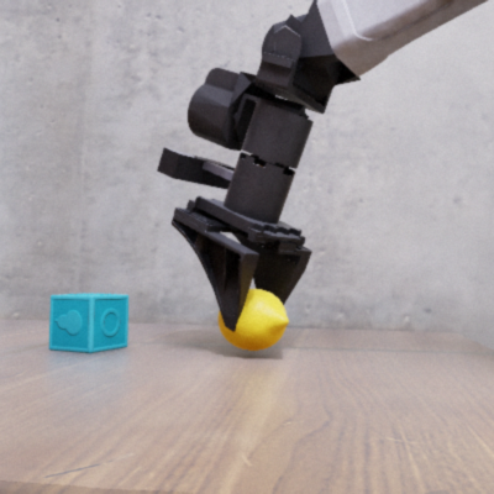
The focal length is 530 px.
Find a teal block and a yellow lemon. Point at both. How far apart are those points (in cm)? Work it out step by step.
Teal block: pixel (95, 325), depth ≈ 50.7 cm
Yellow lemon: pixel (256, 325), depth ≈ 48.3 cm
Difference across the image ≈ 15.4 cm
Depth difference = 50.7 - 48.3 = 2.4 cm
Distance = √(difference across the image² + depth difference²) = √(15.4² + 2.4²) = 15.6 cm
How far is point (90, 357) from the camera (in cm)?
48.2
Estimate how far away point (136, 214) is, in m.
0.844
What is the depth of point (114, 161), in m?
0.854
